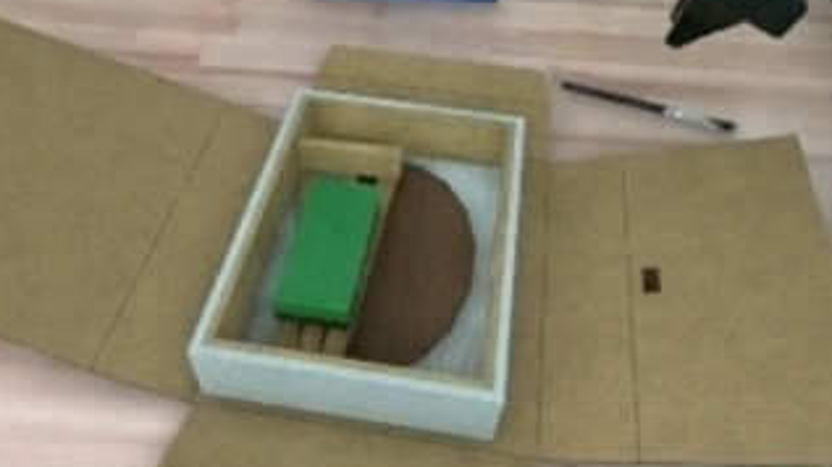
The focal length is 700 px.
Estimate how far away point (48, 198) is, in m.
0.402
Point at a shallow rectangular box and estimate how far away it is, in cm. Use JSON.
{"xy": [447, 148], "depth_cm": 47.9}
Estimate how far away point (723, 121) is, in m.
0.526
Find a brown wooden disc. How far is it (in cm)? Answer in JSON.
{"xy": [439, 224], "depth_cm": 44.4}
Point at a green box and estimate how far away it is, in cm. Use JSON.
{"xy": [326, 268], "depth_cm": 38.4}
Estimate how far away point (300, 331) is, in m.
0.388
